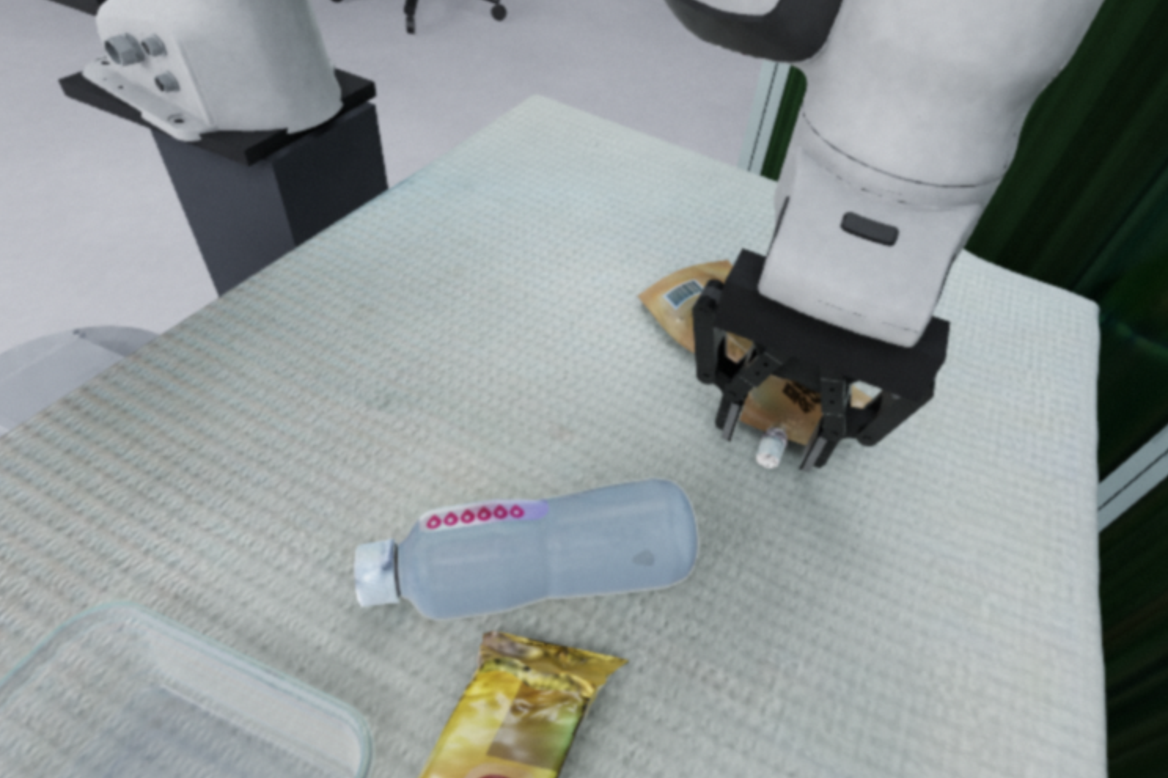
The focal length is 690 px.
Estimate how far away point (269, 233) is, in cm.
67.2
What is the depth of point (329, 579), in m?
0.360
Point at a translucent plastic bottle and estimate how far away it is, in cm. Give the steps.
Pixel: (632, 530)
Endpoints: (538, 500), (552, 598)
Span in pixels = √((552 - 538)² + (598 - 500)²) = 99 px
Real span ≈ 4.9 cm
Depth = focal length × real span / span in pixels = 690 × 4.9 / 99 = 34.2 cm
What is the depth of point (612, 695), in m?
0.341
